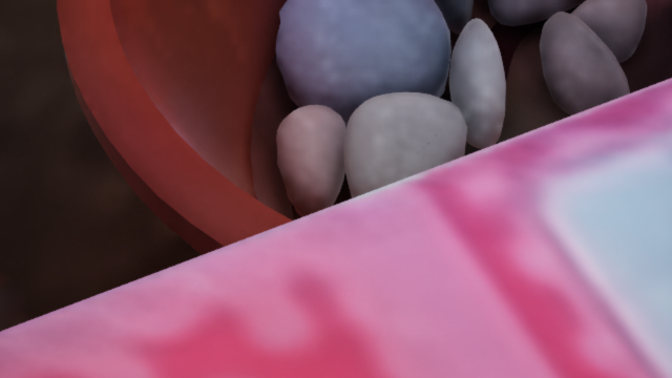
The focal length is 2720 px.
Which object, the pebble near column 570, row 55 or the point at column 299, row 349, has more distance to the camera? The pebble near column 570, row 55
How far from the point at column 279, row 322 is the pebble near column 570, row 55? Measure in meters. 0.433 m
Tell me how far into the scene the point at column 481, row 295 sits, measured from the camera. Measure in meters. 0.300 m
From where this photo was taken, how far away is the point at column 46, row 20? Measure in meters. 0.793 m
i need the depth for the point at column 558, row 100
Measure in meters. 0.740 m
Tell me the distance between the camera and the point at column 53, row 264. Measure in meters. 0.726 m
